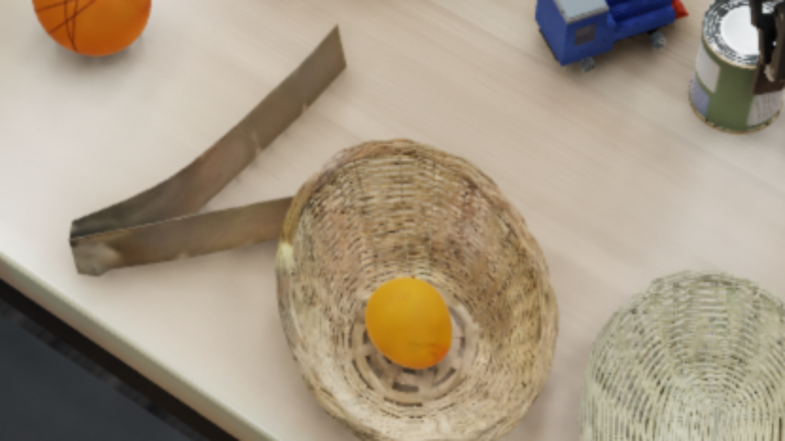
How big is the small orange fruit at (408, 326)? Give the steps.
True span ≈ 5.9 cm
Edge pixels: (408, 276), (408, 366)
Span in the image = 366 - 276 = 90 px
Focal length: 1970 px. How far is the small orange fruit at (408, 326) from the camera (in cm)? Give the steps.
Depth = focal length × true span / span in the image = 1970 × 5.9 / 90 = 129.1 cm
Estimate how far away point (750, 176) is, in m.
1.374
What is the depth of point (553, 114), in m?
1.414
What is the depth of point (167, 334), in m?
1.341
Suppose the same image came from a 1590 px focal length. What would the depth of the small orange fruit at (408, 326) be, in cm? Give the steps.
Depth = focal length × true span / span in the image = 1590 × 5.9 / 90 = 104.2 cm
